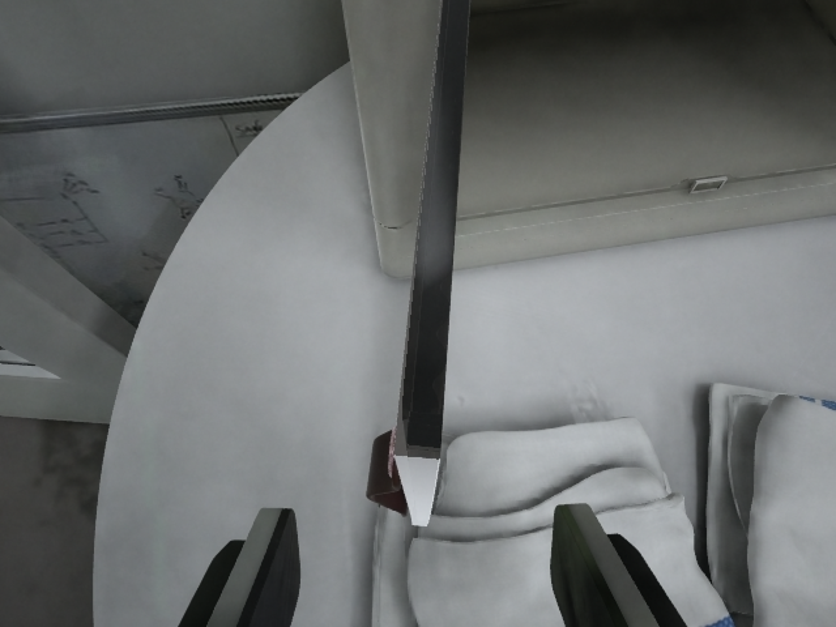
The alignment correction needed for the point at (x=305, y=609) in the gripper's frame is 0.067 m left and 0.162 m down.
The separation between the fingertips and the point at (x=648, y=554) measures 0.205 m.
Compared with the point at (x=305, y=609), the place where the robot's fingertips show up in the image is higher.
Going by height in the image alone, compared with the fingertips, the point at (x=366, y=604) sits lower.
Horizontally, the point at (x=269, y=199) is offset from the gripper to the left.
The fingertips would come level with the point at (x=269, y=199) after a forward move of 0.333 m.
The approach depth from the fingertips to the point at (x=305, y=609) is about 0.144 m.
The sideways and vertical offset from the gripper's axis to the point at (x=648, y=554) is 0.117 m right and 0.111 m down.
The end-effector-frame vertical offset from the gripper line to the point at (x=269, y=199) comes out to 0.064 m up.
